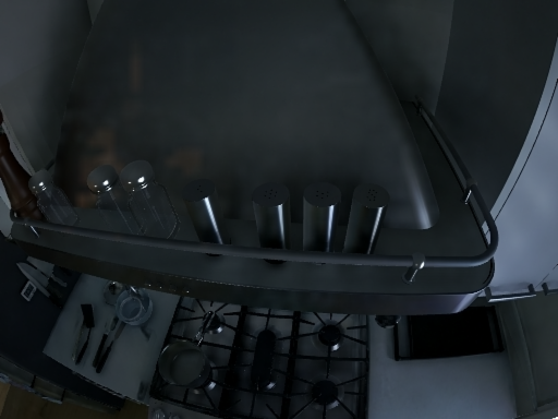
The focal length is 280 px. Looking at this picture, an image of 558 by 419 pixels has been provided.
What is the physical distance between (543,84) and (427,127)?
27.6 cm

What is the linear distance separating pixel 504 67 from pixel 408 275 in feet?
1.122

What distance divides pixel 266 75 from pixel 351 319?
1.018 m

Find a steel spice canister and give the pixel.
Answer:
[361, 215]

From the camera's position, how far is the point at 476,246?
0.888ft

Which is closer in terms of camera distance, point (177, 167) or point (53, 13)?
point (177, 167)

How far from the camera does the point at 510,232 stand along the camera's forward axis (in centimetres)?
36.5

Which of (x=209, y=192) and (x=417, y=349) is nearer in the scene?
(x=209, y=192)

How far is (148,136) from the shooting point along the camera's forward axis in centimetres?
31.3

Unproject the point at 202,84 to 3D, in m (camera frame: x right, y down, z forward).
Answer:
(-0.087, -0.142, 0.286)

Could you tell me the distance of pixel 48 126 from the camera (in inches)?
17.79

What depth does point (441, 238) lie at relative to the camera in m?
0.284

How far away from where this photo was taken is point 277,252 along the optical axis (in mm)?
246

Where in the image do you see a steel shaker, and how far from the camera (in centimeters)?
(273,228), 24.0 centimeters

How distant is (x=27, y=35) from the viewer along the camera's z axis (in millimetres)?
324

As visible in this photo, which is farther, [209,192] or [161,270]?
[161,270]

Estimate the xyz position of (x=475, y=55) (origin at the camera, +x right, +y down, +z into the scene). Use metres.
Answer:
(0.345, -0.270, 0.348)

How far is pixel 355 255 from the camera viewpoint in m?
0.237

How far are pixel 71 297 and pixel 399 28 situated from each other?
5.571 feet
